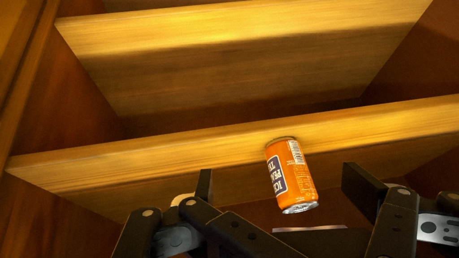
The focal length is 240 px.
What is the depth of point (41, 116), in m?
0.408
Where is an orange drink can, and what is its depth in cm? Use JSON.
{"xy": [285, 166], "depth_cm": 34.6}
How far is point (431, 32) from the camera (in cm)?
59.8
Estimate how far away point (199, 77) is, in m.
0.676
